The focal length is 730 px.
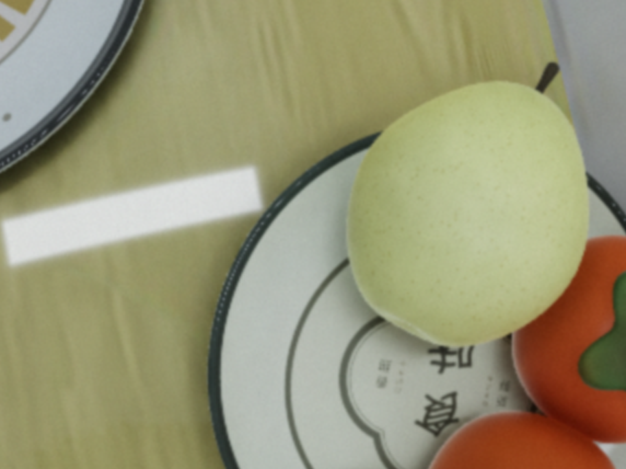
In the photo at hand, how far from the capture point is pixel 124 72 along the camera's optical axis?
0.253 metres

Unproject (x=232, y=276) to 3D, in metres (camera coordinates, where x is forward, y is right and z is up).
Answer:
(0.234, -0.026, -0.013)

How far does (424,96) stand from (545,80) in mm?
52

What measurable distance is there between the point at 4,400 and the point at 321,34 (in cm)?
17.3

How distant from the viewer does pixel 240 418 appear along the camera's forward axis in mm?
237

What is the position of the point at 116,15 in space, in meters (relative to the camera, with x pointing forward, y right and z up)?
(0.240, -0.068, 0.076)

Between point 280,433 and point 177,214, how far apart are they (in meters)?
0.083

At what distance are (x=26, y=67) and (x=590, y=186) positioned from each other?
20.9 centimetres

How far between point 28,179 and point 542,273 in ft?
0.565

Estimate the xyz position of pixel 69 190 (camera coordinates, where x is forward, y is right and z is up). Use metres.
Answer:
(0.246, -0.085, 0.017)

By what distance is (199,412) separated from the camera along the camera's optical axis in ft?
0.812

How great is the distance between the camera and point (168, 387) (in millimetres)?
246

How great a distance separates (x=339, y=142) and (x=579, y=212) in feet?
0.316

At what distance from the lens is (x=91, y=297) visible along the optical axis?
0.802 ft

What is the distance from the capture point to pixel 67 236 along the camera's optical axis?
24.5 centimetres

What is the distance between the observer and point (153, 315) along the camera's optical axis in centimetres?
24.8

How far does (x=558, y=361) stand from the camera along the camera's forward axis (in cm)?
22.1

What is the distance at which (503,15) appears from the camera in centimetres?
28.2
